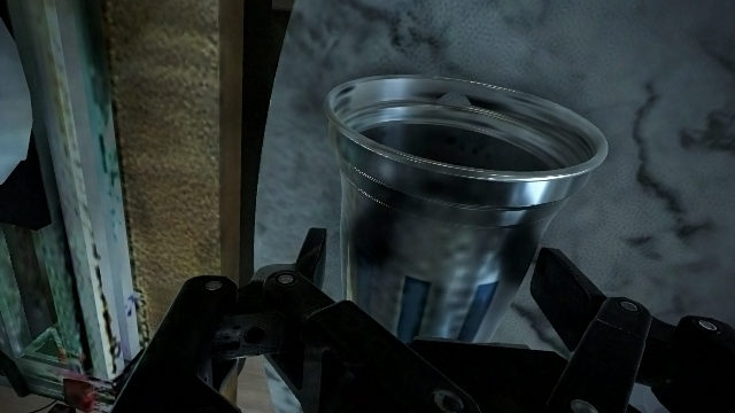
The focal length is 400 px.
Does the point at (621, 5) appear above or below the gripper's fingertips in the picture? Above
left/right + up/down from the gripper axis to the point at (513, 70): 1.5 inches to the right, 2.7 inches up
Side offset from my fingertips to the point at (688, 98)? 4.3 inches to the right
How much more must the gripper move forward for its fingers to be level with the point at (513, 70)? 1.2 inches
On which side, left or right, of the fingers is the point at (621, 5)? Right
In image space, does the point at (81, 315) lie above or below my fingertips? Below
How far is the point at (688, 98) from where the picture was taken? 6.6 inches
